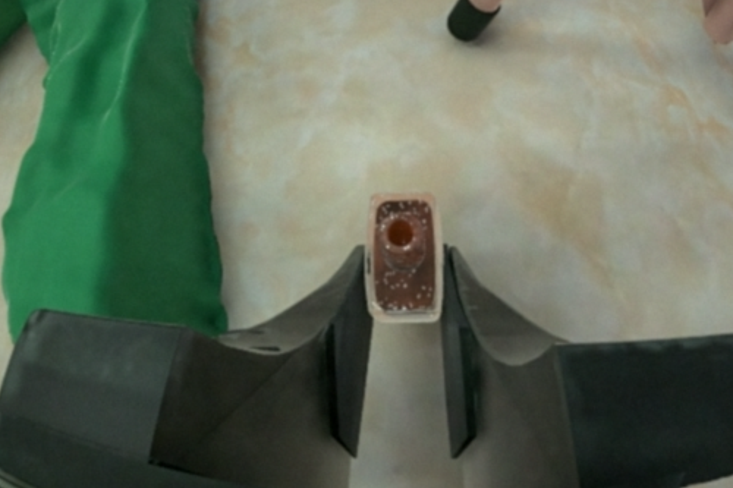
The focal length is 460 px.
The green cloth at 123,27 sideways from the fingers: how far?
left by 0.145 m
How far does the arm still need to advance before the fingertips are even with the green cloth at 123,27?
approx. 0.103 m
